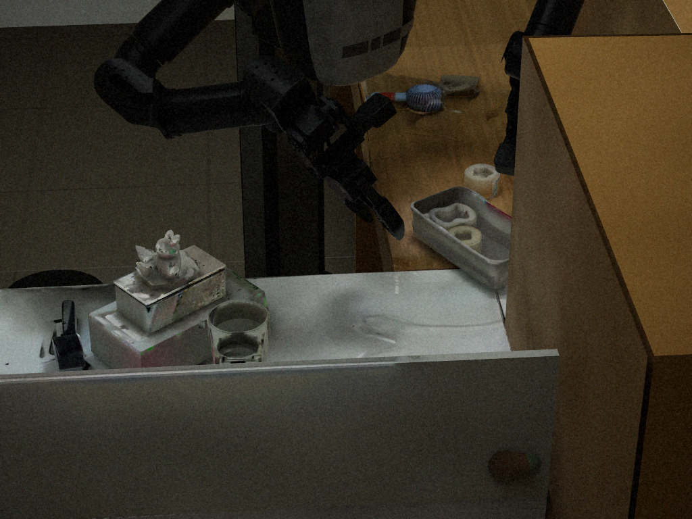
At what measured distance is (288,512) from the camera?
246.9 cm

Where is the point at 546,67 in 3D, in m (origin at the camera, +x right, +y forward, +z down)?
(0.292, 2.439, -0.279)

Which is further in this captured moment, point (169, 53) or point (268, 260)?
point (268, 260)

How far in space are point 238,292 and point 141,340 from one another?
19.9 centimetres

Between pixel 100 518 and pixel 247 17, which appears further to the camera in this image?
pixel 247 17

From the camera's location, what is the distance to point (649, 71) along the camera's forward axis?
2428 mm

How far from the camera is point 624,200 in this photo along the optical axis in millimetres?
2121

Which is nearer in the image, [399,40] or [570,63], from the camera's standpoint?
[570,63]

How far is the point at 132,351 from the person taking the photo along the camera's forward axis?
2.642m

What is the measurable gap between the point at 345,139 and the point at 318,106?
0.090m

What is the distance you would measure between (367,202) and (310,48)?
0.360 metres

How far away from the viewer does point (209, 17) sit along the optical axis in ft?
9.148

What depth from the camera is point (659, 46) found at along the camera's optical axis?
2.498 metres

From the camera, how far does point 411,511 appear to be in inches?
97.91

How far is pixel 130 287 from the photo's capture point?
266.6 cm

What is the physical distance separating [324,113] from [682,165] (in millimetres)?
663

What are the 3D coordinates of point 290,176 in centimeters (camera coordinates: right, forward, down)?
(-11.1, 332.2, -16.6)
